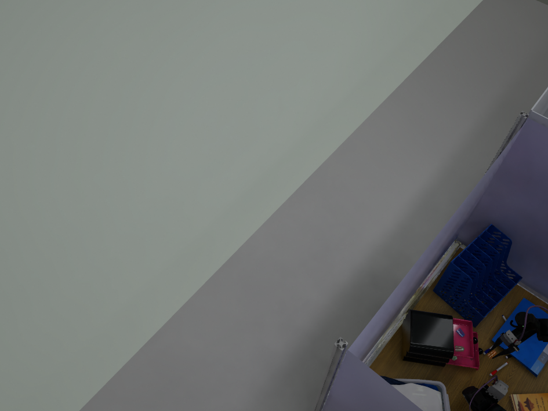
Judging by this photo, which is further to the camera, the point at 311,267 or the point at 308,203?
the point at 308,203

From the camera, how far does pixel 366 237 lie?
368.6 cm

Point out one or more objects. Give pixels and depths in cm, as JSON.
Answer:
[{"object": "white basket", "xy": [447, 410], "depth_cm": 222.7}, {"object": "black drawer box", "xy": [429, 336], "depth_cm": 232.0}, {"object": "blue file rack", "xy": [463, 279], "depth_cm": 239.8}]

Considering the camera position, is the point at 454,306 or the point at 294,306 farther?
the point at 294,306

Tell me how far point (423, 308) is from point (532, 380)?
0.564m

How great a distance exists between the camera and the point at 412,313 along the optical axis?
237.8 cm

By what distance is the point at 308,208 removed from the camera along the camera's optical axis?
381.0 cm

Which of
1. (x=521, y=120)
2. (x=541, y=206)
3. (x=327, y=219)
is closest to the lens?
(x=521, y=120)

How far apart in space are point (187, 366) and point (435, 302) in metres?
1.512

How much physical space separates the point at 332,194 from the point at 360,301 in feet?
2.781

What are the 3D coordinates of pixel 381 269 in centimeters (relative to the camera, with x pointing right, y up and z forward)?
(72.1, -42.8, 355.2)

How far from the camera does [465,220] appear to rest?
8.406 ft

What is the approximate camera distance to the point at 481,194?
237.9cm

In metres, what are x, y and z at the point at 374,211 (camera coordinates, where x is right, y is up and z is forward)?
(0.727, -0.042, 3.807)

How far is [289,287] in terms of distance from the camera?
3470 mm

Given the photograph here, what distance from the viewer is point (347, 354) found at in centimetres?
156.2

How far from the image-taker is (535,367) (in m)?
2.406

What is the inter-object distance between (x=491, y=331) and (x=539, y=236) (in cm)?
50.5
